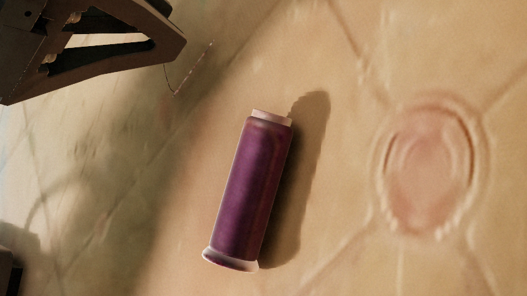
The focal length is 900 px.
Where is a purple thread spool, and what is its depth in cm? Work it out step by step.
Pixel: (266, 127)
Edge pixels: (228, 268), (277, 115)
Span in pixels = sqrt((277 - 228)^2 + (268 - 115)^2) = 161 px
Physical span ≈ 6.1 cm
Distance = focal length * physical span / span in pixels = 900 * 6.1 / 161 = 34.1 cm
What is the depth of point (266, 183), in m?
0.345
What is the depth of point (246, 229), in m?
0.343
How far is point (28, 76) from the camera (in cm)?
34.8
